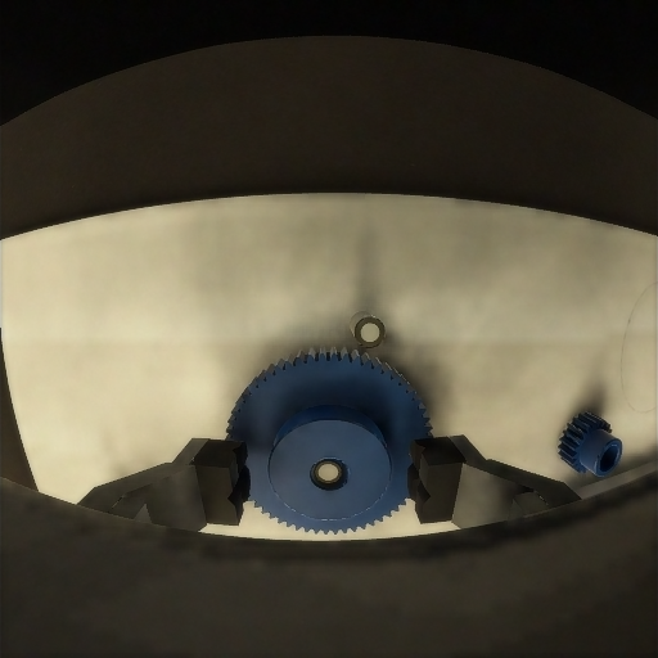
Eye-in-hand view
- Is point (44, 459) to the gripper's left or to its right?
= left
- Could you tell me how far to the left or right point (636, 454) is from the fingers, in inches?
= right 6.0
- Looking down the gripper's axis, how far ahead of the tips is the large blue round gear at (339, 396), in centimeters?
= 0.6
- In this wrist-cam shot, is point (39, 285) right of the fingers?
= no
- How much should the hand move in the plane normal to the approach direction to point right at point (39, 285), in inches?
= left 4.4, then up 2.1
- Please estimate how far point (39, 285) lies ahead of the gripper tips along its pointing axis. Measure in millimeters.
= 15
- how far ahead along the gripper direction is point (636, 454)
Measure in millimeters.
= 15
